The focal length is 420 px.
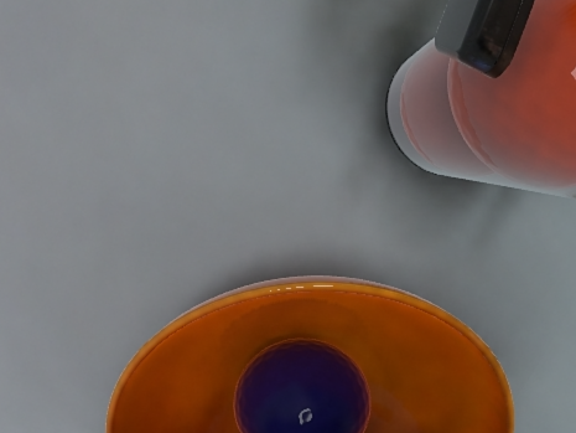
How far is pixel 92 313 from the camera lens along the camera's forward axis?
148mm

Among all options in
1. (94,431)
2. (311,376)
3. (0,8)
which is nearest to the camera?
(311,376)

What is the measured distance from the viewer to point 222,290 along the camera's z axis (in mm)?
146

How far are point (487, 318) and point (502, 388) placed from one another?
0.183ft

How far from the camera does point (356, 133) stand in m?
0.14

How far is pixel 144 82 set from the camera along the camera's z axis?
0.444 ft

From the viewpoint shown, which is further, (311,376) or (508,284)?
(508,284)

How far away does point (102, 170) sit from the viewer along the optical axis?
0.459 ft

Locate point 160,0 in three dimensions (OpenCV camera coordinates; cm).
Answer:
(-4.6, -7.6, 13.1)

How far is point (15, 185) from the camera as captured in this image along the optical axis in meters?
0.14

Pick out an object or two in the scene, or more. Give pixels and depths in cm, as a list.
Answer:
- blue ball (278, 401): 10.6 cm

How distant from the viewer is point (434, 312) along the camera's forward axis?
9.1cm

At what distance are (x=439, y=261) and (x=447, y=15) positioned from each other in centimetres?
10.2

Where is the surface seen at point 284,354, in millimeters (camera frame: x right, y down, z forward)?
(-1, 40, 117)

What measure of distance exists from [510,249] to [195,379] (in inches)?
4.79

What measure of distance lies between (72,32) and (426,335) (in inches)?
6.31

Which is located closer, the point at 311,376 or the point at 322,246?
the point at 311,376

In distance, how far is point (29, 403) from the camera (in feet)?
0.51
